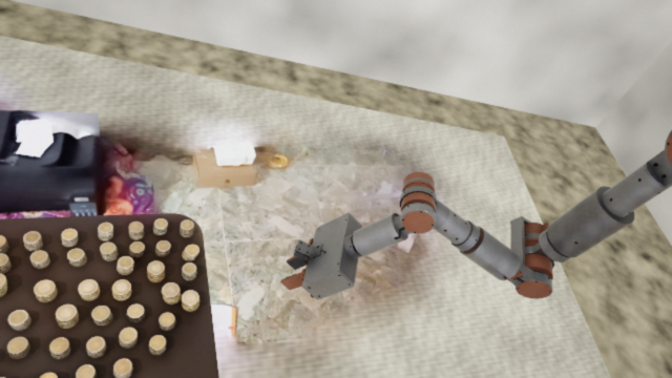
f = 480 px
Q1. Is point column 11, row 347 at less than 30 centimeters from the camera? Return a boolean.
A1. False

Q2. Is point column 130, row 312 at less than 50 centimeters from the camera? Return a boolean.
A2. False

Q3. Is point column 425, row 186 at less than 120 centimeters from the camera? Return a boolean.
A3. True

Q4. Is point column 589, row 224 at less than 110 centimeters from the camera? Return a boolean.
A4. True

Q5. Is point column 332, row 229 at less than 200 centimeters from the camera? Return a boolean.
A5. True

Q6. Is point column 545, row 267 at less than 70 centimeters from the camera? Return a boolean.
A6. False

